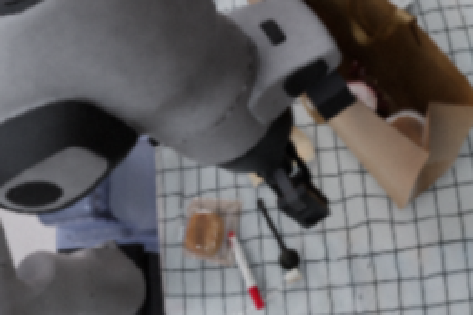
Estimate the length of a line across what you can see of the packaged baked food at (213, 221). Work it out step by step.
Physical span ≈ 11.7 cm
Endpoints: (203, 261), (220, 198)
Span in pixels = √((220 − 203)² + (261 − 198)²) = 65 px
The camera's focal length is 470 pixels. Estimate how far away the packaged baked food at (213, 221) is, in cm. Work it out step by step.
Depth = focal length × physical span / span in pixels = 470 × 11.7 / 65 = 84.6 cm
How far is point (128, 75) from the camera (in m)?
0.20
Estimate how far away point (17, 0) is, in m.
0.16
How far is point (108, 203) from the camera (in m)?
0.95
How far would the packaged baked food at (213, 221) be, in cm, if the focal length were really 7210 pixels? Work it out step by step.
Depth = focal length × physical span / span in pixels = 7210 × 11.7 / 65 = 1297.8 cm
